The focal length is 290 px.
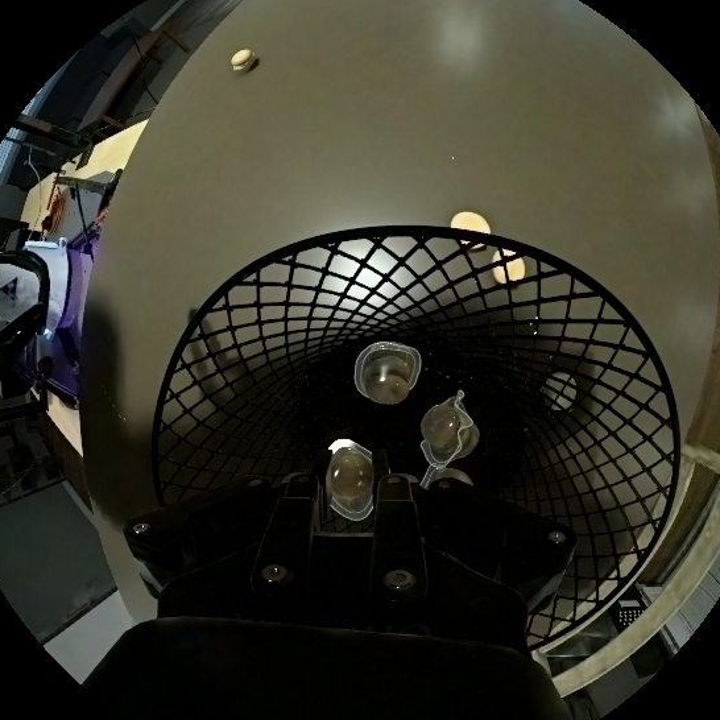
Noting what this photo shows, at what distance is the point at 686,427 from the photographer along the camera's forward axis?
0.418 ft

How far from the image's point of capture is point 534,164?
14.5cm

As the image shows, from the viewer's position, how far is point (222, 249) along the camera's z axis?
0.199 m

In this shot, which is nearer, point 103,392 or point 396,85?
point 396,85

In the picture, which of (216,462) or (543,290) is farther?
(216,462)

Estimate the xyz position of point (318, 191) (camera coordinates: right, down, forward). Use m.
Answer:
(-0.029, -0.117, 0.179)

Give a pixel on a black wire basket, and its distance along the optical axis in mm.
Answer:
(481, 236), 64 mm

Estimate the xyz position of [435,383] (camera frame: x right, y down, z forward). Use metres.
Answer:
(0.046, 0.014, 0.174)

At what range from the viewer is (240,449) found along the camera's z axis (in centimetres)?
20.9

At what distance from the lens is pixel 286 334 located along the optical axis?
0.118m

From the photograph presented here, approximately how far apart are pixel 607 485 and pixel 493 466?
0.089 m

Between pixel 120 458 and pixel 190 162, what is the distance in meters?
0.335

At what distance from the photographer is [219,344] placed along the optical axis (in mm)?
205

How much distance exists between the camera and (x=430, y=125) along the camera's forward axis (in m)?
0.158

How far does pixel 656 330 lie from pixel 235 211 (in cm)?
32.9

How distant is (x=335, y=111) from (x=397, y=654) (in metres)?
0.270

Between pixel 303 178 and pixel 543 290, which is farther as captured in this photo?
pixel 303 178

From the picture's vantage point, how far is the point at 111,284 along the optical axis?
236 millimetres
